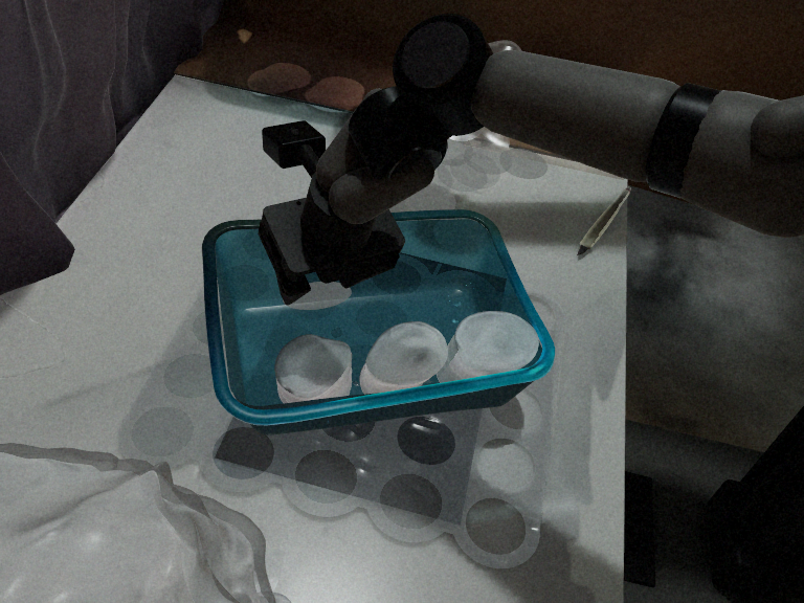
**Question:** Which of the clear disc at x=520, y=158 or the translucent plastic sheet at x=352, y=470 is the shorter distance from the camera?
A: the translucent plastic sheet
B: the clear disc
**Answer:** A

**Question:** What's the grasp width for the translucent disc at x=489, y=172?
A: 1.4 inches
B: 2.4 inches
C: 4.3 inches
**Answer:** B

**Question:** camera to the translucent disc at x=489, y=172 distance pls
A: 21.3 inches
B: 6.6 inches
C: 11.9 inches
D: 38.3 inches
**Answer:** D

